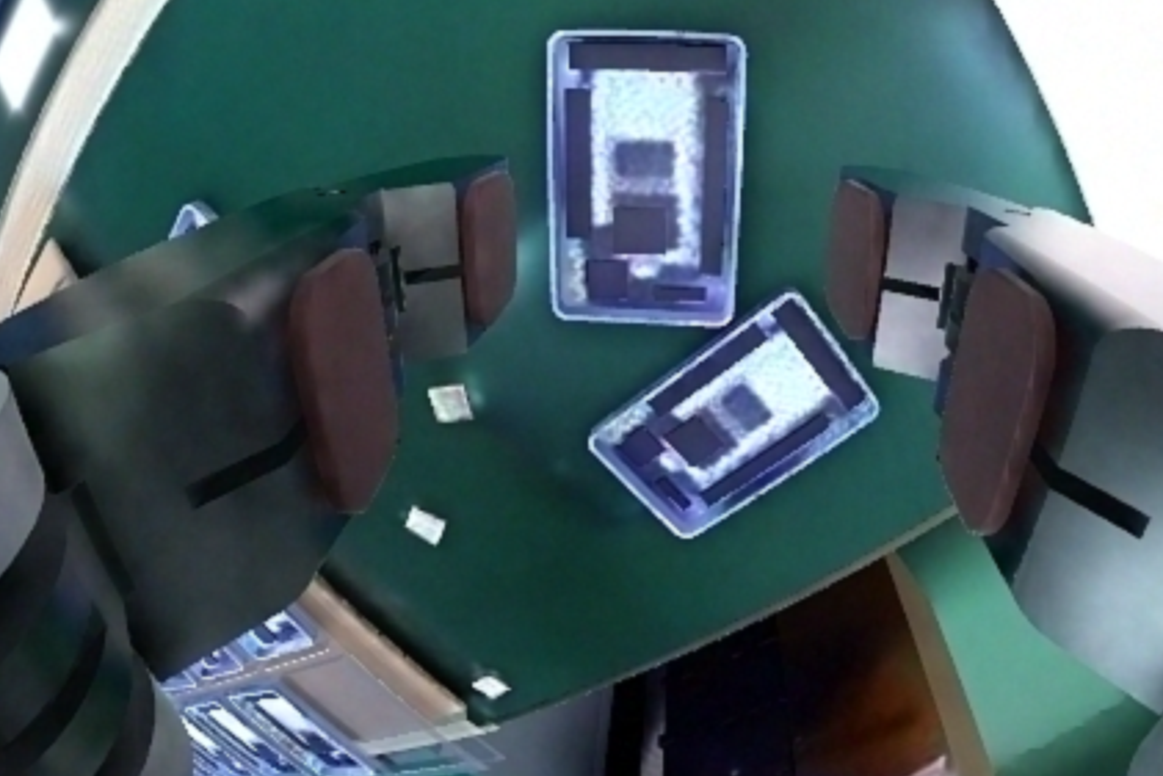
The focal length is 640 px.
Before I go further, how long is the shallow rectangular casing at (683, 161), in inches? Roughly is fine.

4 in.

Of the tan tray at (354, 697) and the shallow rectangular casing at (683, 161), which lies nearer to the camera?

The shallow rectangular casing.

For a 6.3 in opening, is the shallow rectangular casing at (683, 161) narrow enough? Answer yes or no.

Yes.

